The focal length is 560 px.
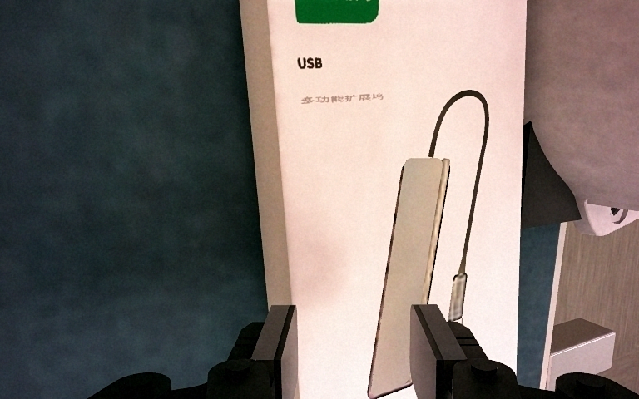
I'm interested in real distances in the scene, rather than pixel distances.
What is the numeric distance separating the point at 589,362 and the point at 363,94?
1.020ft

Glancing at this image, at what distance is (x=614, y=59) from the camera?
0.208 m

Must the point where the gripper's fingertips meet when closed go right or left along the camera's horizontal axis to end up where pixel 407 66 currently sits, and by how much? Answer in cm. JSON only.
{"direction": "right", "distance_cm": 2.0}

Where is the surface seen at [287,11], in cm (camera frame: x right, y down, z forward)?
(-0.9, -5.5, 16.3)

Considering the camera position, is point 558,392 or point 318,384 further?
point 318,384

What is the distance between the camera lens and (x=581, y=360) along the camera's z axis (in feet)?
1.263

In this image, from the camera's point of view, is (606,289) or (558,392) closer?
(558,392)

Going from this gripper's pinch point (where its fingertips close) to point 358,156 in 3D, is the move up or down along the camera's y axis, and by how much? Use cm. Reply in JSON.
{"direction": "up", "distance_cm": 5.4}

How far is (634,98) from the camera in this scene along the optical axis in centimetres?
20.8

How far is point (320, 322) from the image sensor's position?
0.190 meters

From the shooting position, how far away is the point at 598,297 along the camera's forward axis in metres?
1.696

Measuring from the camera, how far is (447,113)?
20.3cm

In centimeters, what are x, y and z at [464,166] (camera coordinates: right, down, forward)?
(5.6, -1.3, 21.3)

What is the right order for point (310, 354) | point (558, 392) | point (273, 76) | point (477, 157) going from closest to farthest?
1. point (558, 392)
2. point (273, 76)
3. point (310, 354)
4. point (477, 157)

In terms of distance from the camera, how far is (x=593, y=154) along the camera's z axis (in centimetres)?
23.6

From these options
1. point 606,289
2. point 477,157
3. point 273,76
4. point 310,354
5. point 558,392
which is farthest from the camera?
point 606,289

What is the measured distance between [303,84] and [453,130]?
6.7cm

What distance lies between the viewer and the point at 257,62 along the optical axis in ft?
0.563

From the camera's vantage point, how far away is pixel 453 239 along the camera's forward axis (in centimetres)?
21.7

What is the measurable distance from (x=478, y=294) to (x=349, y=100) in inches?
4.11

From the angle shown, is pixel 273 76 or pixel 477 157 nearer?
pixel 273 76

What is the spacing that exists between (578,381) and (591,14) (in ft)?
0.526

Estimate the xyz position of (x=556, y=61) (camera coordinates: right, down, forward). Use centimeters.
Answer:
(9.5, -5.5, 22.4)

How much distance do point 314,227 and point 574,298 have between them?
1.654 metres

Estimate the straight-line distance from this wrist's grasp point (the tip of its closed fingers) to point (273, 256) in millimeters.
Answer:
50

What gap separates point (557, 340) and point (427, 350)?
0.981 ft

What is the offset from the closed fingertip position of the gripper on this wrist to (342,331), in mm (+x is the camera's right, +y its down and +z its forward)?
(-1, 6, 45)
